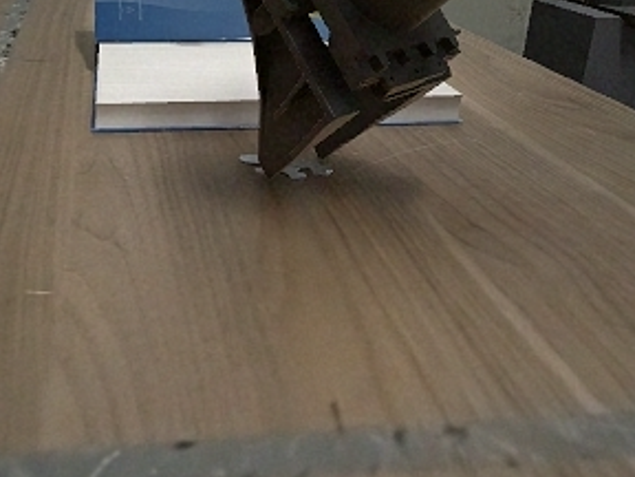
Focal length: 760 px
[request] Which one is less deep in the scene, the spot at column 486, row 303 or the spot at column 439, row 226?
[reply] spot at column 486, row 303
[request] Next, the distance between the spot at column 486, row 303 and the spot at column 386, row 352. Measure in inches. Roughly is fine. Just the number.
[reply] 2
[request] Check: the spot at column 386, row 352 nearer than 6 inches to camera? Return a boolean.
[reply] false
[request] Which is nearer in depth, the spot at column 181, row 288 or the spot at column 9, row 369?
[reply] spot at column 9, row 369
